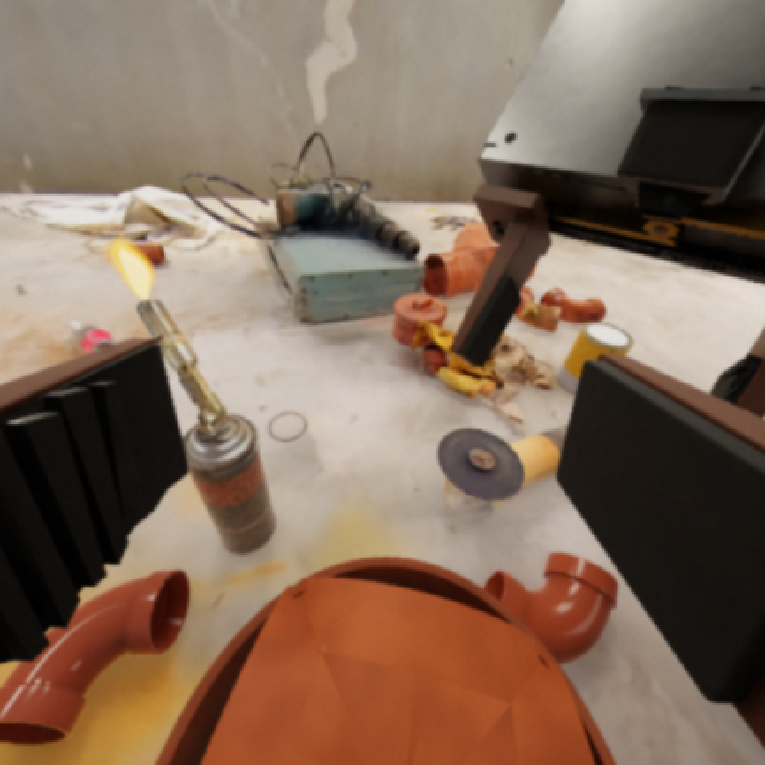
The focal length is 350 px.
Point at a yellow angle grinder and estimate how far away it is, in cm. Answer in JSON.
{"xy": [481, 474], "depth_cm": 40.3}
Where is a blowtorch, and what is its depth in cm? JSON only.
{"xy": [232, 509], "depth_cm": 34.2}
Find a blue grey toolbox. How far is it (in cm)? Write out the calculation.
Position in the image: (366, 280)
Opposite edges: (281, 282), (423, 264)
Apparent size = sqrt((423 - 281)^2 + (282 - 264)^2) = 143 px
True size: about 33.8 cm
Depth = focal length * true size / apparent size = 350 * 33.8 / 143 = 82.7 cm
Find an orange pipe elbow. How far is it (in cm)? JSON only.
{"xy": [121, 631], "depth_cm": 29.8}
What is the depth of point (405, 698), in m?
0.080
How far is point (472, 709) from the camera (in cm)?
8.1
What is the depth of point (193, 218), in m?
1.195
